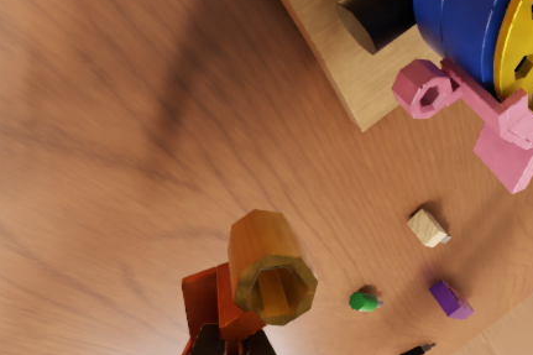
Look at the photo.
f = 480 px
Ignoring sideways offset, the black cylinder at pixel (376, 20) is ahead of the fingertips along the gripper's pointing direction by 7.5 cm.
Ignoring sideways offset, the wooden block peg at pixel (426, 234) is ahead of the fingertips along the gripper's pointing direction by 17.2 cm.
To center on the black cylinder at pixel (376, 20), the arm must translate right.
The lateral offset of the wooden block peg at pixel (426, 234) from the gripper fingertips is 13.4 cm right.
